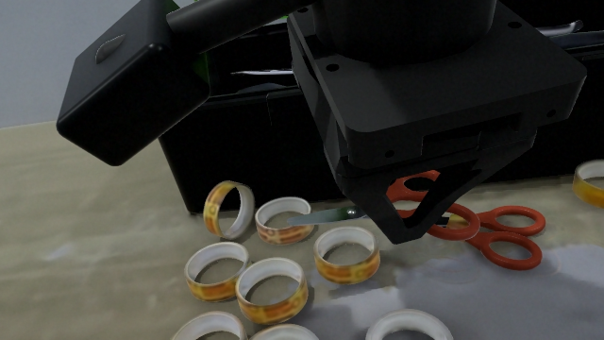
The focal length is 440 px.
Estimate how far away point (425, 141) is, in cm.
13.4
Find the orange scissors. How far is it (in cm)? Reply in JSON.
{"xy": [484, 242], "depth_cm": 23.5}
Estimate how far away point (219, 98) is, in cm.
25.9
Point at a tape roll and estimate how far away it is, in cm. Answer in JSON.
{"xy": [246, 218], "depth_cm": 29.0}
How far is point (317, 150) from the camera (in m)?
0.276
